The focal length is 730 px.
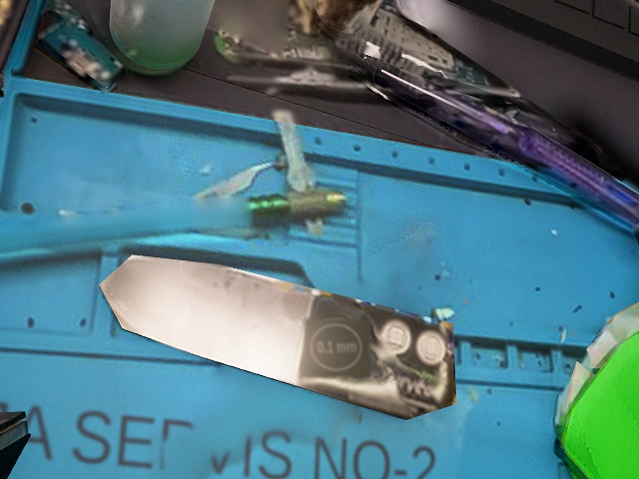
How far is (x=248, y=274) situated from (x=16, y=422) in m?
0.10

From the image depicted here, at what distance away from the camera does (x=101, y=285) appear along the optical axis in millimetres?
223

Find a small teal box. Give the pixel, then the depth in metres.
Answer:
(62, 38), 0.243 metres

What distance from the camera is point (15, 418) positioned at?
0.495 feet

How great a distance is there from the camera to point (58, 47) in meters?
0.24

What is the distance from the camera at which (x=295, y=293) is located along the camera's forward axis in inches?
9.54

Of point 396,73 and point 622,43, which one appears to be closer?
point 396,73

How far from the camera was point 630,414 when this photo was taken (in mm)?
264

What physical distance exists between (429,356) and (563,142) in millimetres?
111

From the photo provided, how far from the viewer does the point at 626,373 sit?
0.878 feet

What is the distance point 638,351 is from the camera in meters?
0.27

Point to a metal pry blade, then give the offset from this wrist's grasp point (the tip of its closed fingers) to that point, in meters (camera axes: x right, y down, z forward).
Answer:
(283,316), offset (0.066, 0.021, 0.077)

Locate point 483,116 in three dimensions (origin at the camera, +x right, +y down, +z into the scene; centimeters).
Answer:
(6.3, -4.8, 28.2)

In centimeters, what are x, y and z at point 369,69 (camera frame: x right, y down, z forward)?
(2.0, -6.6, 28.2)

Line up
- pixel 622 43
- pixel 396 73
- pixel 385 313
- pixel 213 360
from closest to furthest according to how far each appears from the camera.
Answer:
pixel 213 360
pixel 385 313
pixel 396 73
pixel 622 43

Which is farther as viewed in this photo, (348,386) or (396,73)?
(396,73)

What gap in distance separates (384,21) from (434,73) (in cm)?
2.9

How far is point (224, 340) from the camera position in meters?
0.23

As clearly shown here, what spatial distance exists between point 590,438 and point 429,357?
64 millimetres

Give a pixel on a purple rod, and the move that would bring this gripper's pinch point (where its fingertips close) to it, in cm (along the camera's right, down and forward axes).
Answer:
(591, 181), offset (18.6, -2.7, 12.8)
